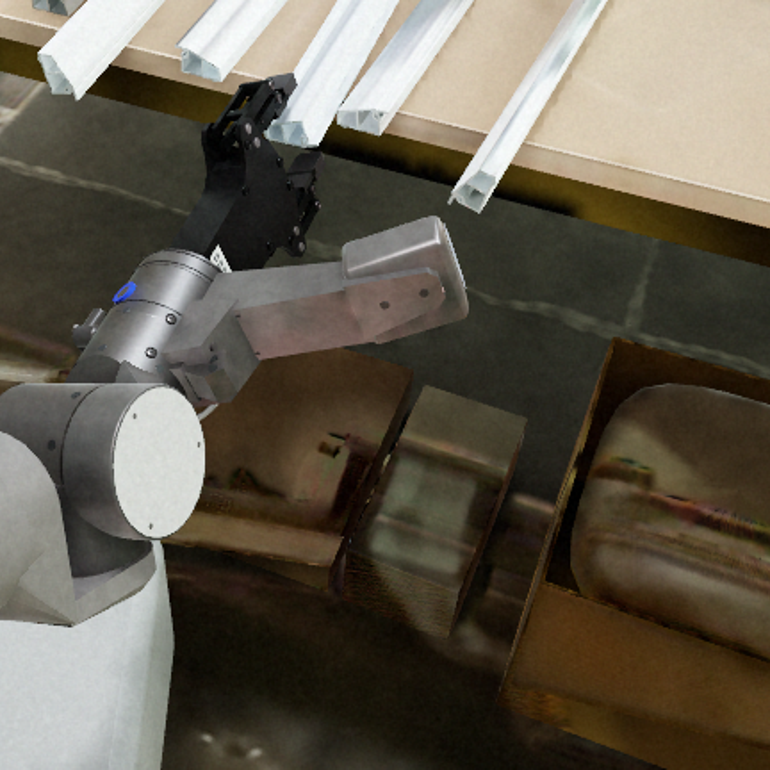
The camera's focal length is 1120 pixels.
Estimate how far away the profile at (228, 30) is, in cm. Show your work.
Physical size ~ 3.6 cm
Edges: (205, 12), (249, 47)
Size in the image = sqrt((249 - 205)**2 + (47 - 12)**2) = 56 px
Depth = focal length * physical size / size in the image = 1120 * 3.6 / 56 = 72.0 cm
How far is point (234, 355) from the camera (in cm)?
52.0
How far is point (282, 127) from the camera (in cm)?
64.8
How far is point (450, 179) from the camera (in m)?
0.717
